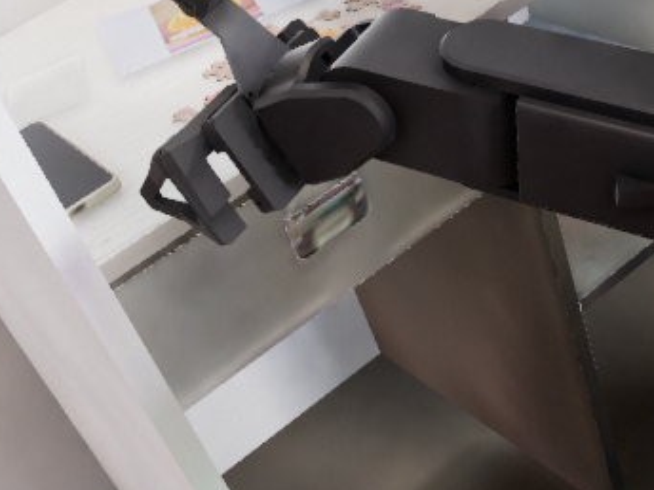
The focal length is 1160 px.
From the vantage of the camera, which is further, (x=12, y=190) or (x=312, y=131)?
(x=12, y=190)

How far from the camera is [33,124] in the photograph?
1.038 meters

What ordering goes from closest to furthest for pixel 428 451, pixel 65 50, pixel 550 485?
1. pixel 65 50
2. pixel 550 485
3. pixel 428 451

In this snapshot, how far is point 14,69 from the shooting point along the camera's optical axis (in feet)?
3.899

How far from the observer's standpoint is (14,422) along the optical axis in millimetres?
1492

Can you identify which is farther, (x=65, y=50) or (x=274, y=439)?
(x=274, y=439)

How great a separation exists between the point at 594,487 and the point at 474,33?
941 millimetres

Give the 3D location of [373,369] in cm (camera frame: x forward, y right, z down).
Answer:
(171.7, 6.9, 18.5)

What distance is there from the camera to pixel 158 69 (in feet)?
3.552

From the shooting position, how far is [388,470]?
1550 millimetres

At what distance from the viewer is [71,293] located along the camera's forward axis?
73.1 centimetres

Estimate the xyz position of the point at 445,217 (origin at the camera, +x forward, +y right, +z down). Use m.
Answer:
(1.036, 0.107, -0.025)

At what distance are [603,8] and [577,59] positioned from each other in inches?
41.69

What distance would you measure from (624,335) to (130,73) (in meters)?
0.845

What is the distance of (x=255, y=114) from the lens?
0.653 metres

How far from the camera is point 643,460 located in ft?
4.672

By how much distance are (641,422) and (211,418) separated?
58.0 cm
